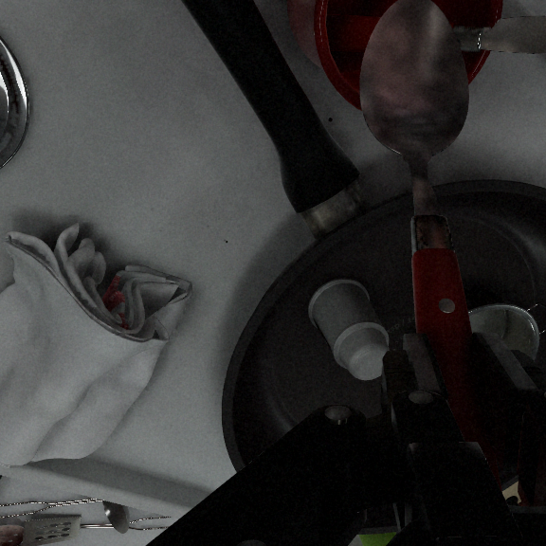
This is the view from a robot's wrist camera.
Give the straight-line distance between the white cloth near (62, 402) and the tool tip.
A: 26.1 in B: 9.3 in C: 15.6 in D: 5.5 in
B
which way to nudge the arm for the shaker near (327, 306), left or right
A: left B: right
A
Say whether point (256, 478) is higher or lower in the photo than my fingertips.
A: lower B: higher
A
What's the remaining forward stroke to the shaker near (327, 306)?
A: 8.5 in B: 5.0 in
A
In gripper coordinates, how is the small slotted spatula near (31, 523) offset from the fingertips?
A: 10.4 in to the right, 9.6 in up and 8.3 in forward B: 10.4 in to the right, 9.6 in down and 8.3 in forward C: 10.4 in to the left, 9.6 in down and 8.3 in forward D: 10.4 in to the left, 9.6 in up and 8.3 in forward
C
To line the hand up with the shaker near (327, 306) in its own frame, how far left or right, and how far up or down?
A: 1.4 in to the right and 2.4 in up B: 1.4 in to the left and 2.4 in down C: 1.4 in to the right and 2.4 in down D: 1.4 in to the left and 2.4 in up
B
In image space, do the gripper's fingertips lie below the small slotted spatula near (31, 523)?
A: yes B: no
B
